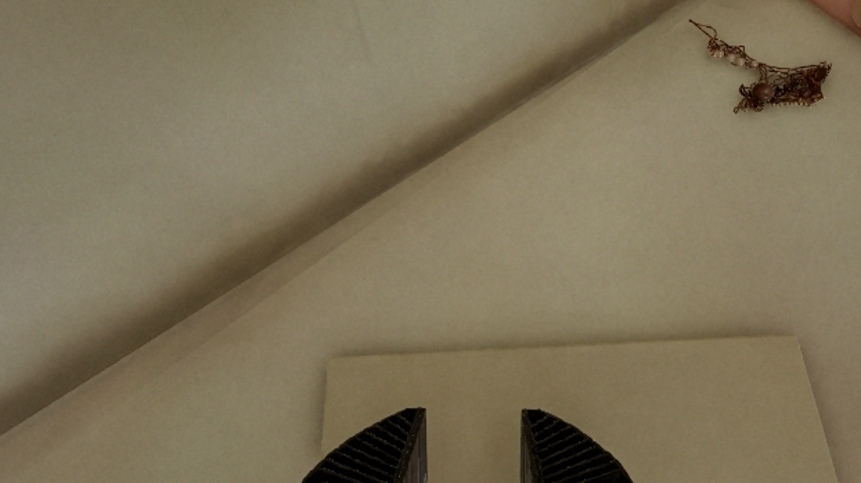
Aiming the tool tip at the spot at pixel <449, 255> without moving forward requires 1.8 cm left and 2.7 cm up.
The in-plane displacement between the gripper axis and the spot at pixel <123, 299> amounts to 15.6 cm left and 2.2 cm up.
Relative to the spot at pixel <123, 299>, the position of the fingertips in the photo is lower.
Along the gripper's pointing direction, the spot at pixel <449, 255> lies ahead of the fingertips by 13.3 cm.
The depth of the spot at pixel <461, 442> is 24.8 cm.
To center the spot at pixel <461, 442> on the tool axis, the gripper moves 0.8 cm left and 3.4 cm down.
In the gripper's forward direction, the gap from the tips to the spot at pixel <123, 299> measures 7.7 cm.
